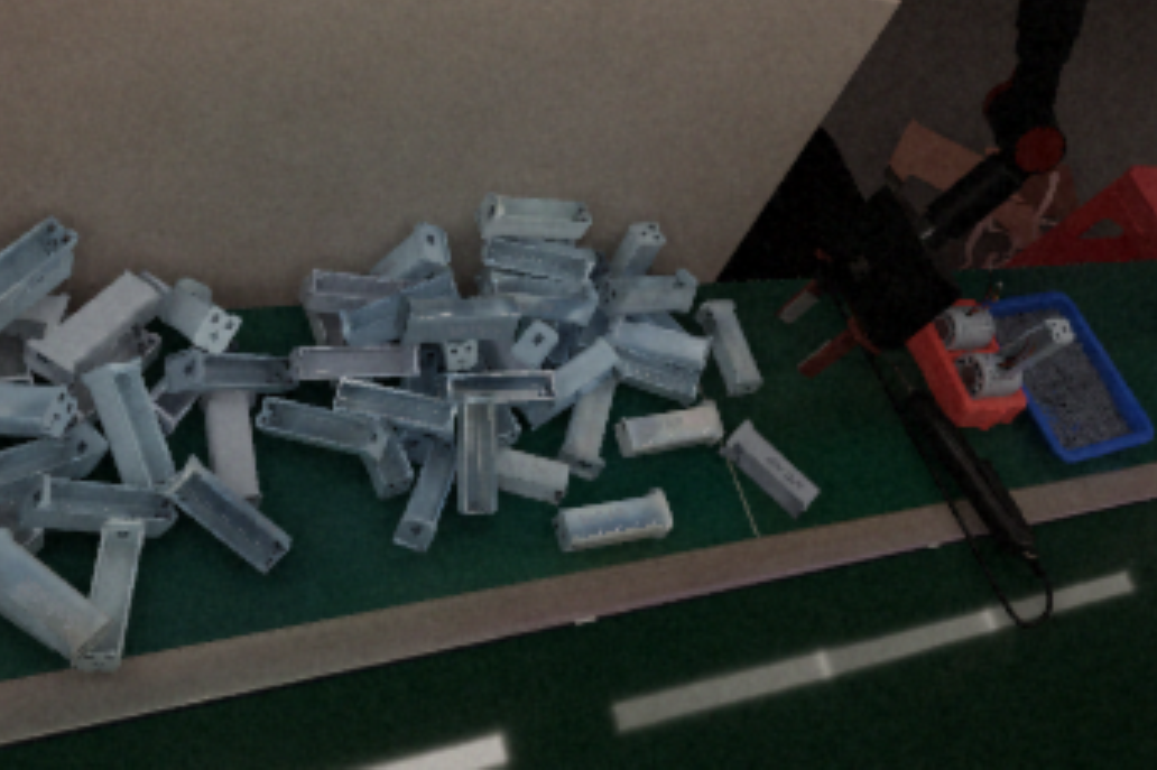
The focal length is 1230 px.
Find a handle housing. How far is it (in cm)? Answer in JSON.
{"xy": [516, 223], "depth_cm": 112.2}
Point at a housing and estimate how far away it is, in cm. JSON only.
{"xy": [751, 458], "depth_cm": 123.2}
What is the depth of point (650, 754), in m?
1.003
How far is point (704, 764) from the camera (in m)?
1.017
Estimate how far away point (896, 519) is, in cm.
126.5
